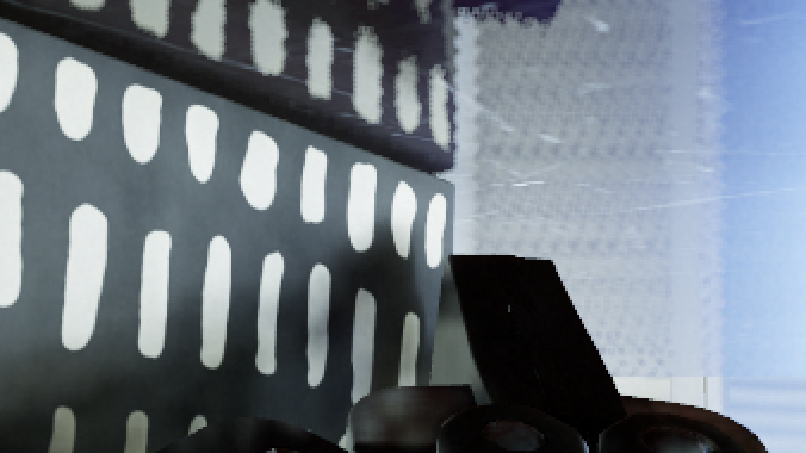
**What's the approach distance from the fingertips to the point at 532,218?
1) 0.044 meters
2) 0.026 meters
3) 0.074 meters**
1

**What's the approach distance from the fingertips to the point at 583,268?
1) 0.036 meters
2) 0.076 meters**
2

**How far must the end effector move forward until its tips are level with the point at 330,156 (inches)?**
0.2 inches

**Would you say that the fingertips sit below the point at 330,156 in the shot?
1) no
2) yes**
2

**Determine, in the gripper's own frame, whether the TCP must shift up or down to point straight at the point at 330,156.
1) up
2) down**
1

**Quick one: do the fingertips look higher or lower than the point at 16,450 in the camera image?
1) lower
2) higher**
2

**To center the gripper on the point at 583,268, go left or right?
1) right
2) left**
1

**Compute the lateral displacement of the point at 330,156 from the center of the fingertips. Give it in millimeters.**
left: 17 millimeters

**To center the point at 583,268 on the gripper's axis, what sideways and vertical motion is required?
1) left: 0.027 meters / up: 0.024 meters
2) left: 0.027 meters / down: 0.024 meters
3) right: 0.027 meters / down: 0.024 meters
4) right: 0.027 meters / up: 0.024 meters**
3

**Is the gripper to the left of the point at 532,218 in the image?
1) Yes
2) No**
1

